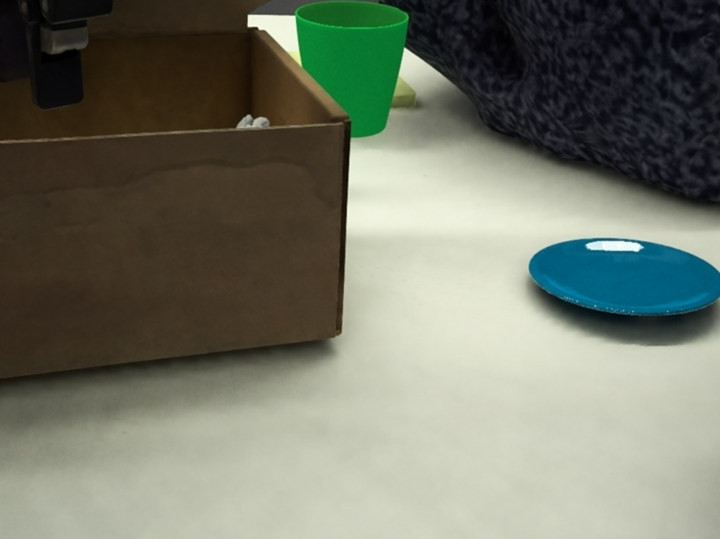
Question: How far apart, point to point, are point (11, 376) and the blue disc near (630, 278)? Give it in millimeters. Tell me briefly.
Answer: approx 314 millimeters

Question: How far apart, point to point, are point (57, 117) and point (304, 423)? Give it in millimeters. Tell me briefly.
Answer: approx 233 millimeters

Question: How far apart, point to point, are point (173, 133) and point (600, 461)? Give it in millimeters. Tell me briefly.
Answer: approx 216 millimeters

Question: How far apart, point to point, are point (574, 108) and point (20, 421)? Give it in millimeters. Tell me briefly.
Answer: approx 402 millimeters

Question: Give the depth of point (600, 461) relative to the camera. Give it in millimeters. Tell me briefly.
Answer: Roughly 457 millimeters.

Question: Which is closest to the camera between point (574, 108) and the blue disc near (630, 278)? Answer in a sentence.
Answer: That would be the blue disc near (630, 278).

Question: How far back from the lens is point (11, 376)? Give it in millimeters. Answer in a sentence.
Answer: It's about 482 millimeters away.

